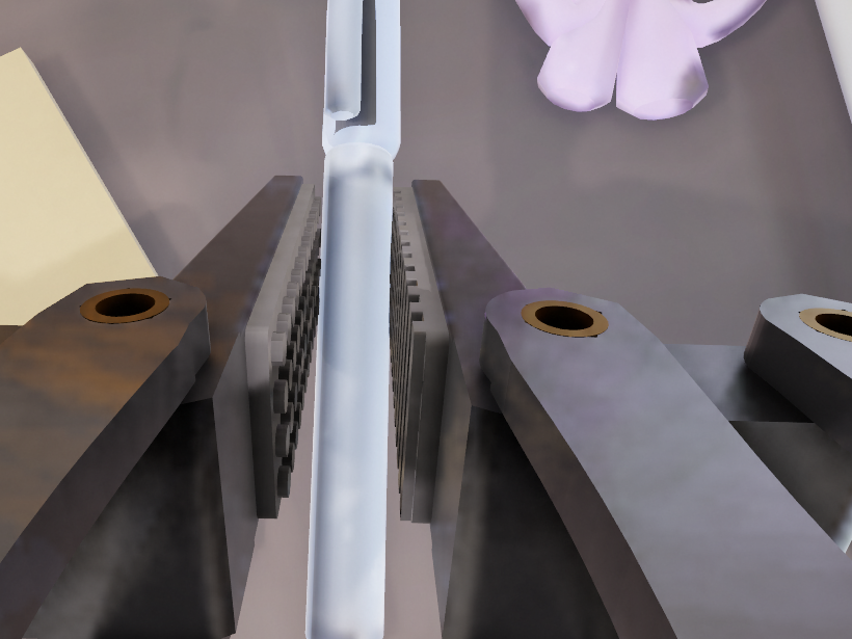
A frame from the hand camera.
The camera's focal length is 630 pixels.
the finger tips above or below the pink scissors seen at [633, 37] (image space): below
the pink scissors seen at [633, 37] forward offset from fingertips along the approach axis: 2.5 inches
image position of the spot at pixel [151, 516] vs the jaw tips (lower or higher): lower
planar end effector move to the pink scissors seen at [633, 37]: 2.5 inches right, 1.2 inches up
